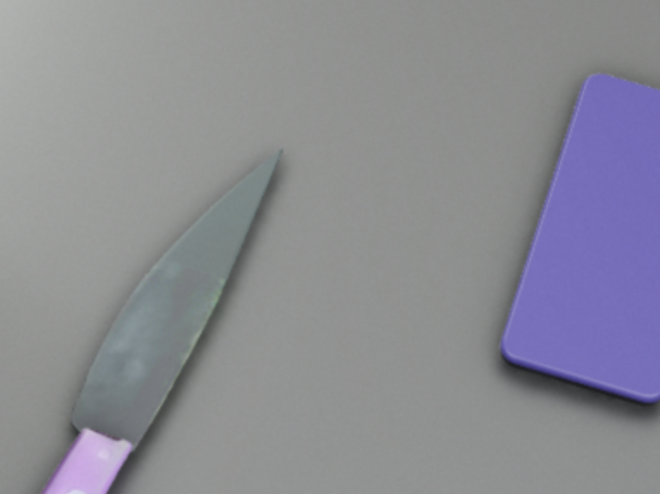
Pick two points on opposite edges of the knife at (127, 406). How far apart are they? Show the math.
Actual size ≈ 3.4 cm
Edges: (83, 383), (153, 421)
Apparent size = √((153 − 83)² + (421 − 383)²) = 80 px
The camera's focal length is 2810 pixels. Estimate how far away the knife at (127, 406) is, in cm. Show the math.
Distance from the camera = focal length × actual size / apparent size = 2810 × 3.4 / 80 = 119.4 cm
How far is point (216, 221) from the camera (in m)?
1.23
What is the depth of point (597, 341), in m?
1.20
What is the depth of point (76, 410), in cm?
118.5
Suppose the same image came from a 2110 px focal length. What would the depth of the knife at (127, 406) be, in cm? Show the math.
Distance from the camera = focal length × actual size / apparent size = 2110 × 3.4 / 80 = 89.7 cm
